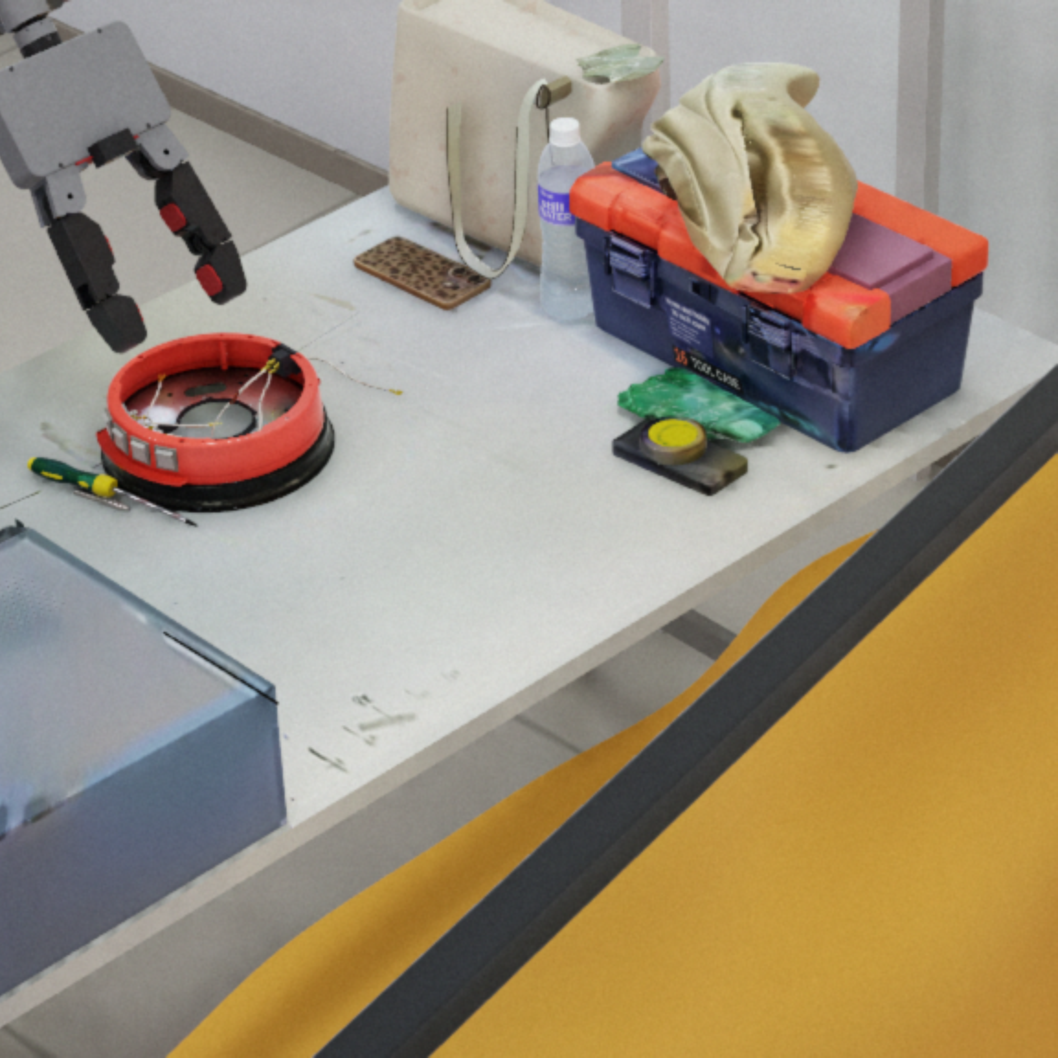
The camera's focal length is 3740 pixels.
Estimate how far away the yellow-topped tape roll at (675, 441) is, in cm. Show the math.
True size ≈ 6.7 cm
Edge pixels: (639, 440), (707, 440)
Size in pixels = 707 − 639 = 68 px
Depth = focal length × true size / size in pixels = 3740 × 6.7 / 68 = 368.5 cm
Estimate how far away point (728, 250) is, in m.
3.688
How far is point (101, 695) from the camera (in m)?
3.225
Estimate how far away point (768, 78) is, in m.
3.779
